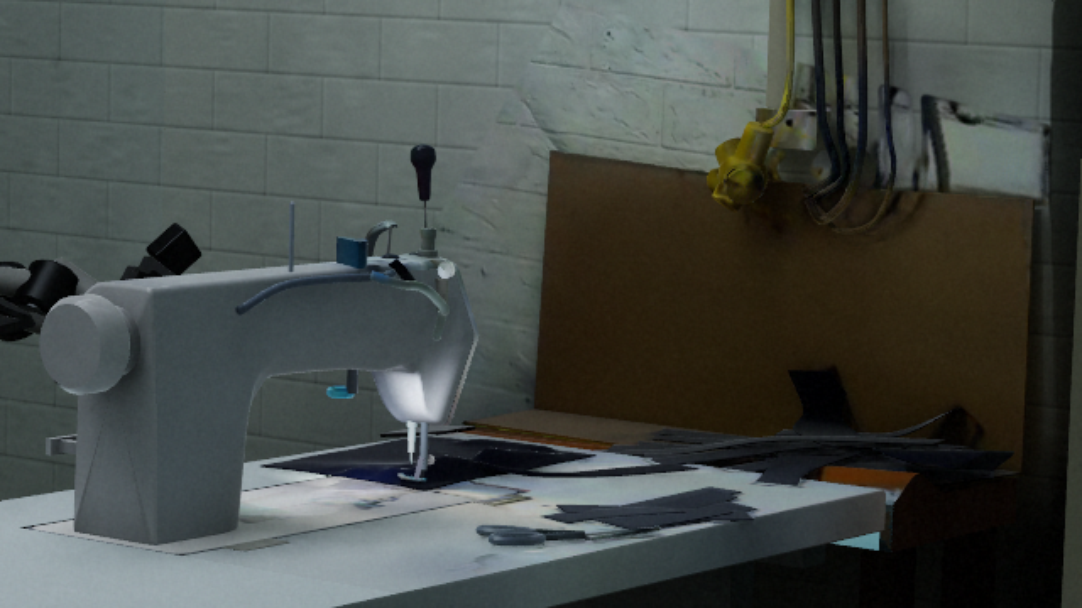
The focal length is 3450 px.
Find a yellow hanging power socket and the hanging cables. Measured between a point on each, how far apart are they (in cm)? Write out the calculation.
Yellow hanging power socket: pixel (741, 181), depth ≈ 357.0 cm
Hanging cables: pixel (814, 210), depth ≈ 357.1 cm
Difference across the image ≈ 8.1 cm
Depth difference = 357.1 - 357.0 = 0.1 cm
Total distance = sqrt(difference across the image^2 + depth difference^2) = sqrt(8.1^2 + 0.1^2) = 8.1 cm
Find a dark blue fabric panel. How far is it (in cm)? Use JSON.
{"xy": [366, 463], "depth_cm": 332.8}
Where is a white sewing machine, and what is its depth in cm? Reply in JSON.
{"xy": [360, 314], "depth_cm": 309.1}
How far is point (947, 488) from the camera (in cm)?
339.9
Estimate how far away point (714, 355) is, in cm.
368.1
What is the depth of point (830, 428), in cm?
354.2
